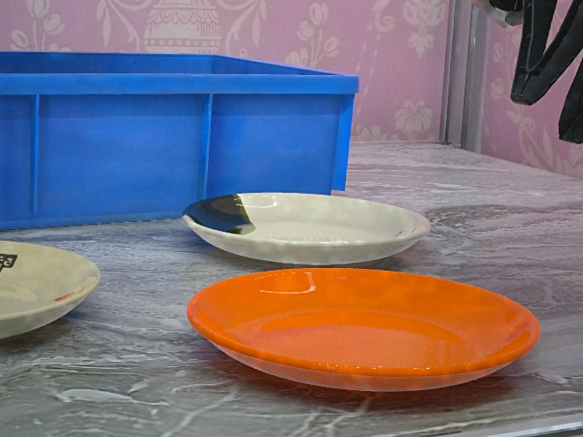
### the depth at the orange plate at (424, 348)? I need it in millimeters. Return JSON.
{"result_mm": 477}

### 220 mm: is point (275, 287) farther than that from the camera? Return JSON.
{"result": true}

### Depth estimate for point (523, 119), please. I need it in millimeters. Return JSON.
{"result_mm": 1166}

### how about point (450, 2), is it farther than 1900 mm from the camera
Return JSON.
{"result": false}

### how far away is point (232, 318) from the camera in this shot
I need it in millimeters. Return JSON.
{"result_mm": 496}

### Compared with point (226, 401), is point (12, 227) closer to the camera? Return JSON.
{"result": false}

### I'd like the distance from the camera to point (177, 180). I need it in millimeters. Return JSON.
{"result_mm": 743}

